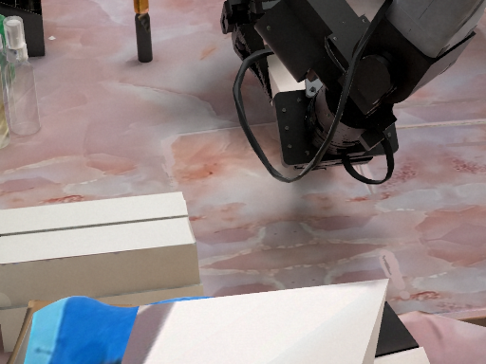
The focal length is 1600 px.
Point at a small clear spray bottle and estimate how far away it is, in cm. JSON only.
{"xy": [25, 124], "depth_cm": 159.5}
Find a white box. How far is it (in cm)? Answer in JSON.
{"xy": [141, 204], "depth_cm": 131.6}
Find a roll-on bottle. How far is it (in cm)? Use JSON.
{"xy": [140, 31], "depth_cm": 171.9}
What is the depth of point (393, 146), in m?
1.38
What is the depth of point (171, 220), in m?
1.29
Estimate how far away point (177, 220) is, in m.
1.29
